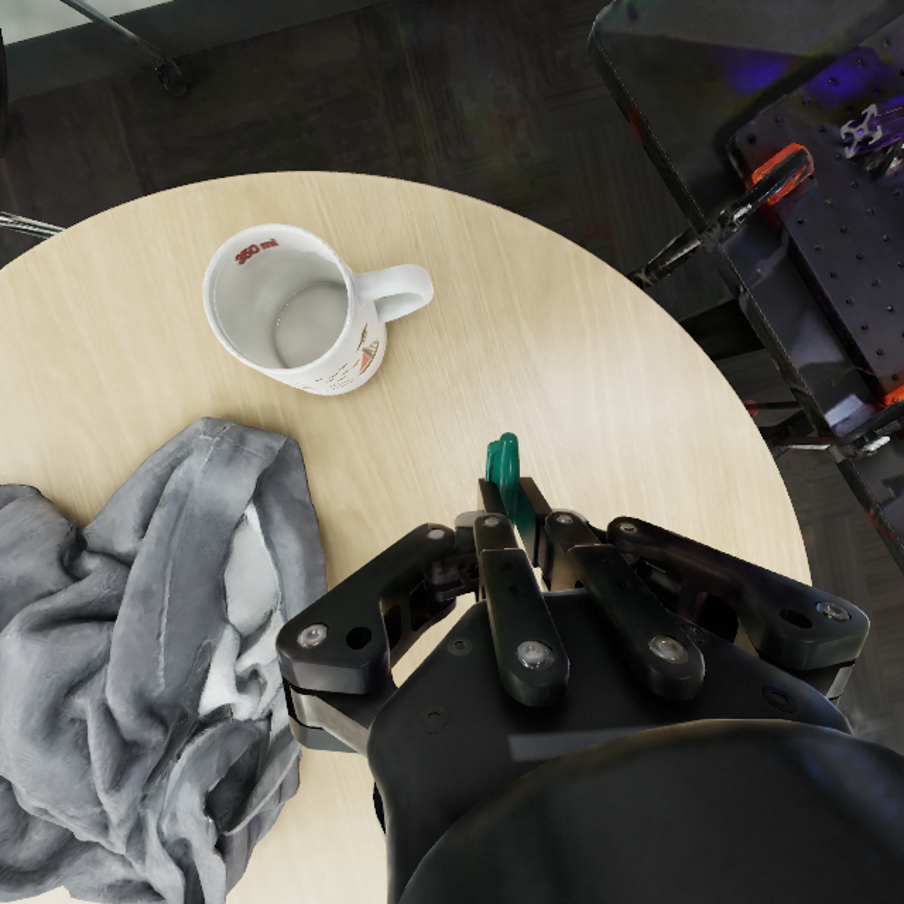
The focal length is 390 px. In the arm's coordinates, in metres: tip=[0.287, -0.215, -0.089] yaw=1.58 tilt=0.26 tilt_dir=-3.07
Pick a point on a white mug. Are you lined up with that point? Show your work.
White mug: pixel (269, 277)
Going straight down, the gripper lands at: (502, 496)
Offset right in the image ≈ -0.149 m
Offset up in the image ≈ 0.142 m
Image right, in the arm's axes = (cos(yaw), sin(yaw)) = (cos(1.58), sin(1.58)) = (-0.009, 1.000)
Image up, in the arm's axes = (-sin(yaw), cos(yaw)) = (-1.000, -0.009)
Move = offset right × image right + offset up × image up = -0.149 × (-0.009, 1.000) + 0.142 × (-1.000, -0.009) = (-0.141, -0.150) m
Target = tip + move = (0.287, -0.215) + (-0.141, -0.150) = (0.146, -0.365) m
Length of the move = √((-0.141)² + (-0.150)²) = 0.206 m
Lined up (within 0.02 m)? 0.206 ≥ 0.02, so no
